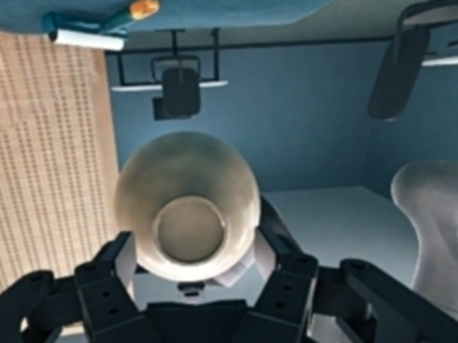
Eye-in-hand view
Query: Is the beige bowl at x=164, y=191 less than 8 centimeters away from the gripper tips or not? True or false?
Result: true
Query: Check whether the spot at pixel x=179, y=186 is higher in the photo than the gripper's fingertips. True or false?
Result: True.
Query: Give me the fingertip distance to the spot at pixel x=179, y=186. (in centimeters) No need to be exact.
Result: 4 centimeters, roughly.
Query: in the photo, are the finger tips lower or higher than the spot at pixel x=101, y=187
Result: In the photo, the finger tips appear lower than the spot at pixel x=101, y=187.
